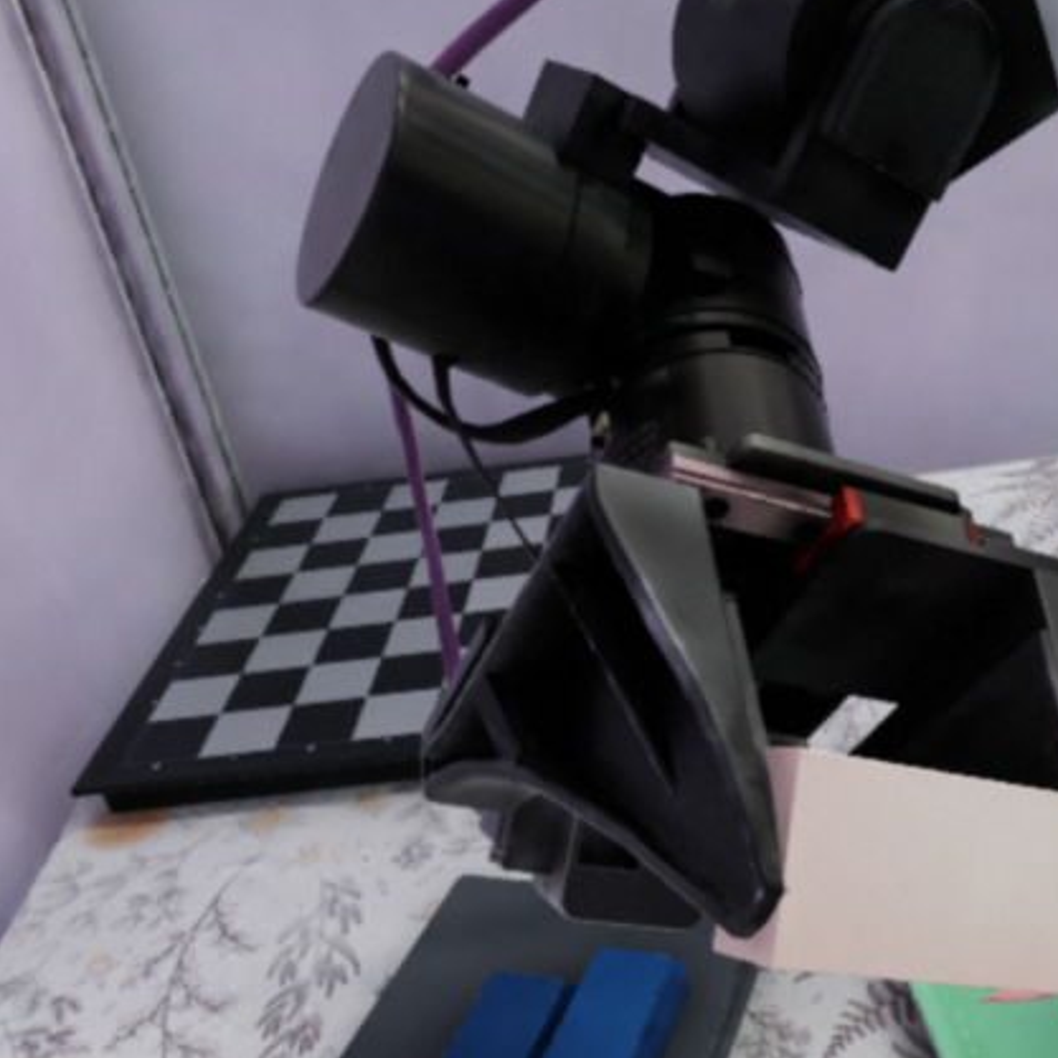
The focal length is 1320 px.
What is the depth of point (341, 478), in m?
0.862
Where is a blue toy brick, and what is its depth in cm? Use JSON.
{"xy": [605, 1011], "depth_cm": 42.0}
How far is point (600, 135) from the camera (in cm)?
28.6
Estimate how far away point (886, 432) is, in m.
0.871
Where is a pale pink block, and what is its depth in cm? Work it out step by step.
Pixel: (1018, 912)
Edges: (910, 981), (945, 773)
Size in pixels = sqrt((945 - 910)**2 + (981 - 773)**2) = 211 px
Real size ~ 3.2 cm
Distance = focal length * real size / size in pixels = 1320 * 3.2 / 211 = 20.0 cm
